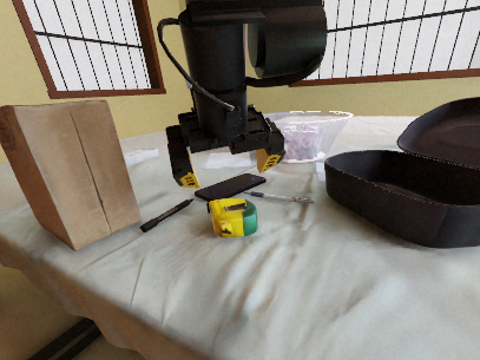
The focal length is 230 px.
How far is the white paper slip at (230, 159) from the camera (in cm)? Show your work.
True size ≈ 14.6 cm
Endpoints: (206, 161), (249, 158)
Size in pixels = √((249 − 206)² + (161 − 158)²) = 43 px
Depth = focal length × true size ÷ size in pixels = 230 × 14.6 ÷ 43 = 78.1 cm
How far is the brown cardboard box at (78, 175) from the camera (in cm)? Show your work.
True size ≈ 20.1 cm
Endpoints: (44, 104), (108, 237)
Size in pixels = √((108 − 44)² + (237 − 104)²) = 148 px
Depth = focal length × true size ÷ size in pixels = 230 × 20.1 ÷ 148 = 31.2 cm
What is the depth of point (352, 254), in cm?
32.4
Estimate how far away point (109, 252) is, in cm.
35.4
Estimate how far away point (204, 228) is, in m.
0.405
